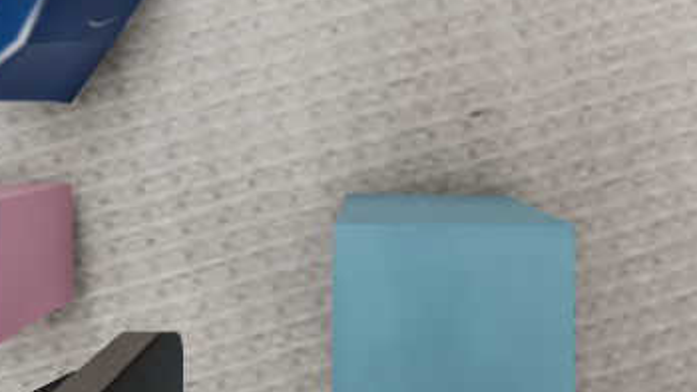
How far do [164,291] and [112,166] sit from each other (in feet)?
0.136

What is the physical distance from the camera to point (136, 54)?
0.525 feet

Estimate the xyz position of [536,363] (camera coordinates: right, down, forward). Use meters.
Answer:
(0.040, 0.033, 0.115)

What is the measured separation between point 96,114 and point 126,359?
0.118m

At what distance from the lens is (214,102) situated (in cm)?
16.1

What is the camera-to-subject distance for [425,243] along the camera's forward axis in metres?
0.113

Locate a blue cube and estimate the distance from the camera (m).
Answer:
(441, 355), 0.115 m

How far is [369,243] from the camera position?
0.371ft

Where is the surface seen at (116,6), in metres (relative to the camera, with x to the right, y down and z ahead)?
(-0.067, -0.056, 0.147)

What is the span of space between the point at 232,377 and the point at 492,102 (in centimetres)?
11.5

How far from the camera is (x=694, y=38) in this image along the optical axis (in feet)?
0.496

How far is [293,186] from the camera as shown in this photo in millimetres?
163

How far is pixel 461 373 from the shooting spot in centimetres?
11.6

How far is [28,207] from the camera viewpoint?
14.6 centimetres
